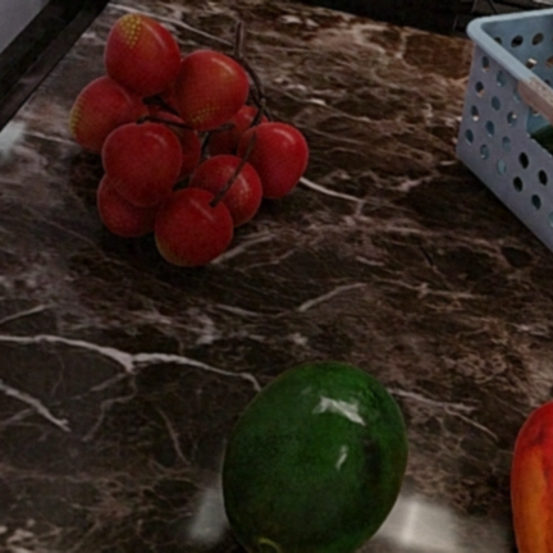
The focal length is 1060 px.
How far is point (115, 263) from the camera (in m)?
0.519
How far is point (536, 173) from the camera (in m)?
0.555
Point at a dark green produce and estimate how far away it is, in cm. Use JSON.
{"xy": [312, 452], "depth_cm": 36.2}
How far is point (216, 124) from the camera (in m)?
0.527
